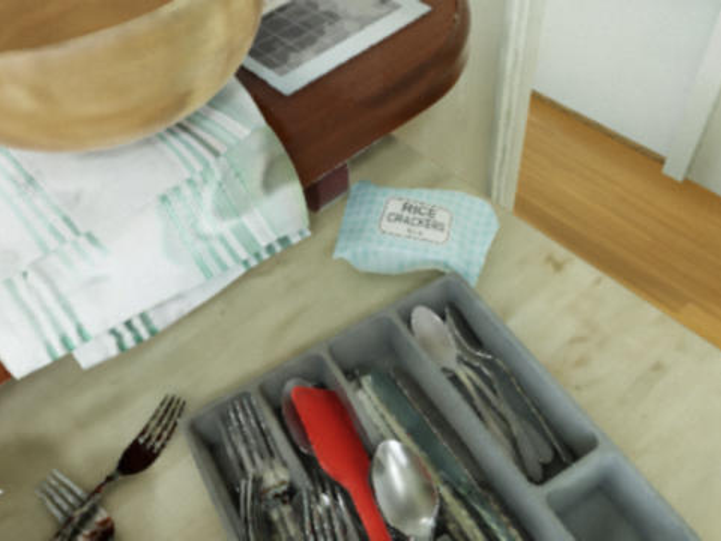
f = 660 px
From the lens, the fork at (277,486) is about 47.6 cm away.
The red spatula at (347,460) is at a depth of 47.3 cm.
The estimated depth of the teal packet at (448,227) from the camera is 58.6 cm.
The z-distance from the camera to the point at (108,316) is 44.0 cm.
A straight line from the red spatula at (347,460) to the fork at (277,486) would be 5.5 cm long.
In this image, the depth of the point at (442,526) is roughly 47.2 cm.
